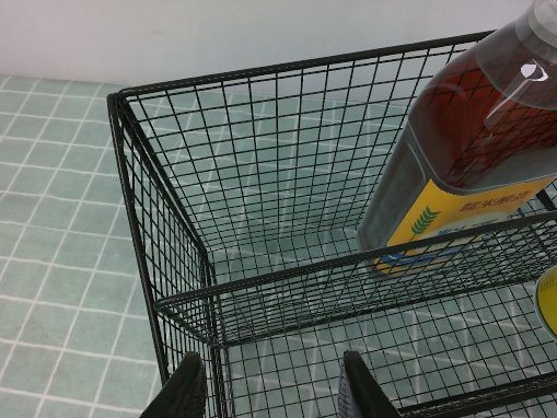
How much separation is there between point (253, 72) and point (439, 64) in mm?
338

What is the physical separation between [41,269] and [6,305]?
4.4 cm

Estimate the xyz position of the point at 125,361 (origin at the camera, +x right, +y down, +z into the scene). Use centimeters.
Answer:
(-14.3, 14.2, 32.3)

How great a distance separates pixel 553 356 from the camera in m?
0.32

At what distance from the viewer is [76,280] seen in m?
0.36

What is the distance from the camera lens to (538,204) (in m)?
0.39

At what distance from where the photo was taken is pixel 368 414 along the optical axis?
9.1cm

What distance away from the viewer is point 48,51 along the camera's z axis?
462 millimetres

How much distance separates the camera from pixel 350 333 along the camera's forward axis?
329 mm

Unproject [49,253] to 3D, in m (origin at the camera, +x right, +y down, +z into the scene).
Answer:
(-0.247, 0.048, 0.373)

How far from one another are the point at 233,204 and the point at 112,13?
262 mm

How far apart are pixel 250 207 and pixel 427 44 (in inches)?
10.49

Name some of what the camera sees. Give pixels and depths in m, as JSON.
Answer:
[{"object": "black wire rack", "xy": [134, 130], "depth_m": 0.176}]

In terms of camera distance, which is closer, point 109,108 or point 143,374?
point 109,108

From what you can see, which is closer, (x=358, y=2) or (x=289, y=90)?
(x=358, y=2)

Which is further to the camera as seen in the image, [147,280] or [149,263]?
[149,263]

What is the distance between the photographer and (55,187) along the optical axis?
0.41 meters

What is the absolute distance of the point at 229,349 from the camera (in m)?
0.33
